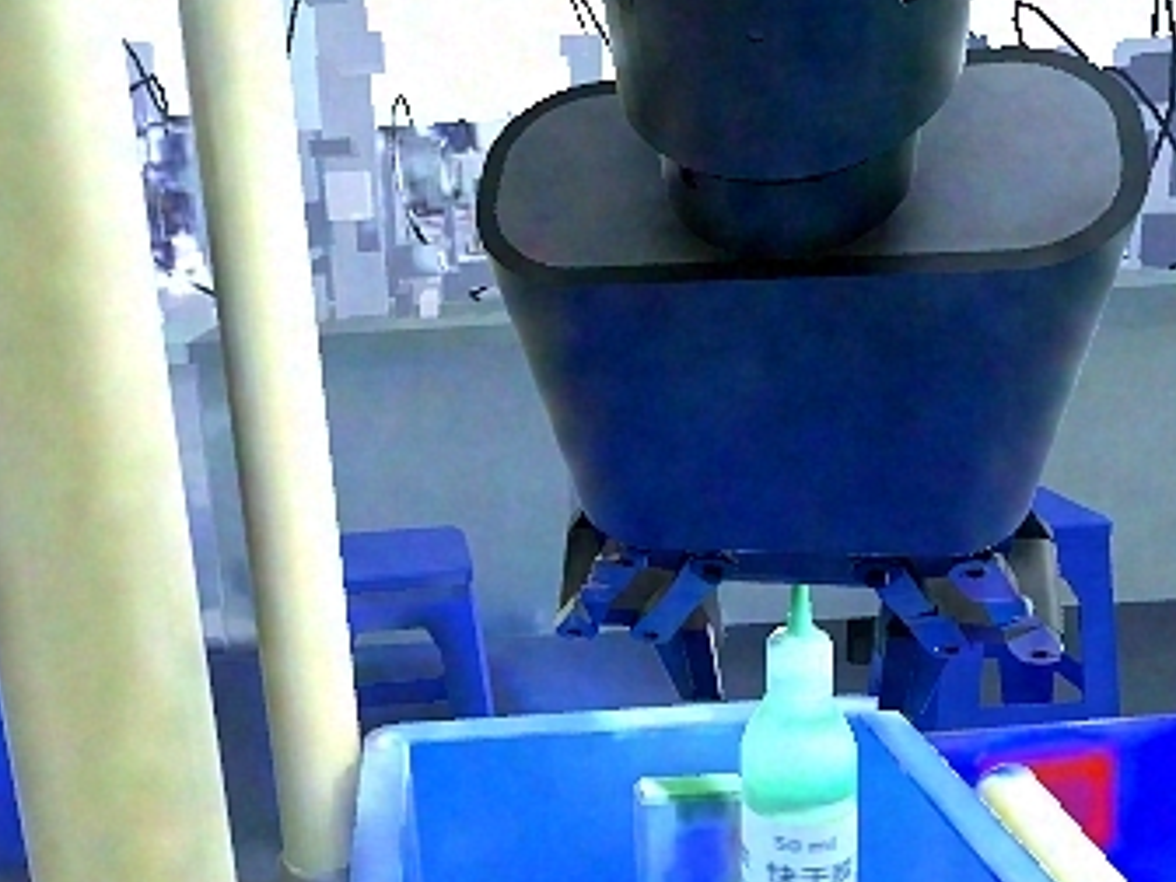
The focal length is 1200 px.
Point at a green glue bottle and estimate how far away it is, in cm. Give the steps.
Location: (796, 778)
Edges: (742, 845), (857, 845)
Apparent size = 857 − 742 = 115 px
Actual size ≈ 3.5 cm
Depth = focal length × actual size ÷ apparent size = 1200 × 3.5 ÷ 115 = 36.5 cm
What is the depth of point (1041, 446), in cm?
21.1
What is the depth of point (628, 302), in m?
0.184
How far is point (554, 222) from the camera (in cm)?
19.0
